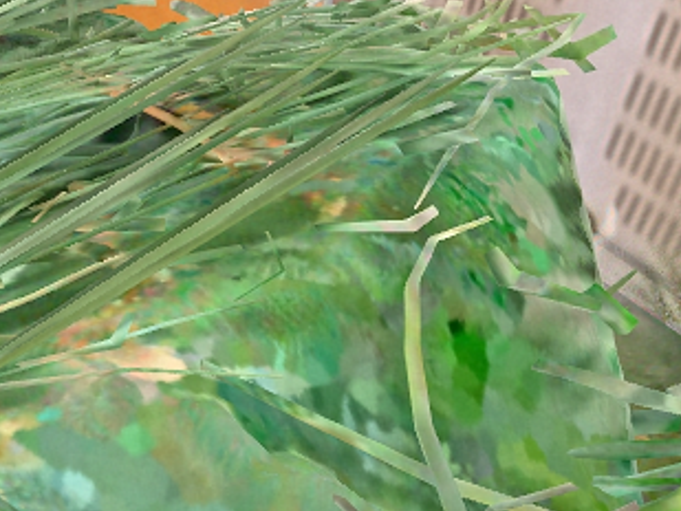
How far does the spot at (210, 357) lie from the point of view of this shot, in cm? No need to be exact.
38 cm.
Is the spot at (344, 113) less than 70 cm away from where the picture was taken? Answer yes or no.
yes
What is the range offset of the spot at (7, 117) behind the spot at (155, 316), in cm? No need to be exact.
9 cm more distance.
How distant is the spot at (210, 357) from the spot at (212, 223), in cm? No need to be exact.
The distance is about 4 cm.
